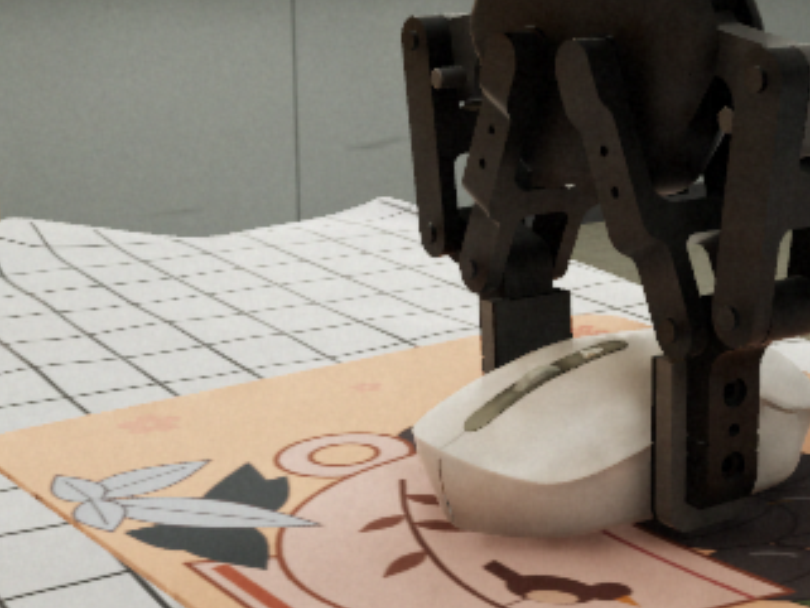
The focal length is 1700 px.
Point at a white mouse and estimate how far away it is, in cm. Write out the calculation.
Location: (584, 445)
Opposite edges: (424, 467), (650, 422)
Size in pixels = sqrt((650 - 424)**2 + (467 - 422)**2) = 230 px
Actual size ~ 5.0 cm
Distance from the camera = focal length * actual size / size in pixels = 1700 * 5.0 / 230 = 37.0 cm
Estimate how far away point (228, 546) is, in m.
0.36
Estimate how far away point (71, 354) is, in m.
0.73
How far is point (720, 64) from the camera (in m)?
0.34
